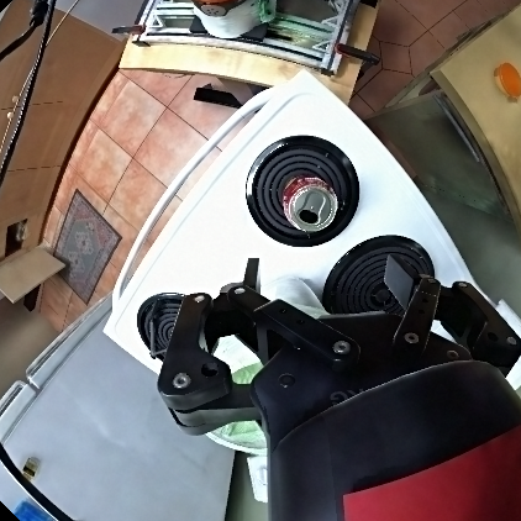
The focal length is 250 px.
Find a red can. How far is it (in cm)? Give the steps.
Pixel: (319, 204)
Opposite edges: (282, 202), (336, 202)
Size in the image = 336 - 282 = 54 px
Actual size: about 6.4 cm
Distance from the camera = focal length * actual size / size in the image = 250 * 6.4 / 54 = 29.6 cm
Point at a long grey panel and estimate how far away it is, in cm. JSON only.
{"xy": [48, 370], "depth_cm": 49.0}
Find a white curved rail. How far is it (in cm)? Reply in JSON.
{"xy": [261, 100], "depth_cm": 39.9}
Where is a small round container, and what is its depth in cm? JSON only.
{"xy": [500, 85], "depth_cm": 27.2}
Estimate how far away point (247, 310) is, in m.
0.101
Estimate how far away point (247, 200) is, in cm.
41.3
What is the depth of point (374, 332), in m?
0.087
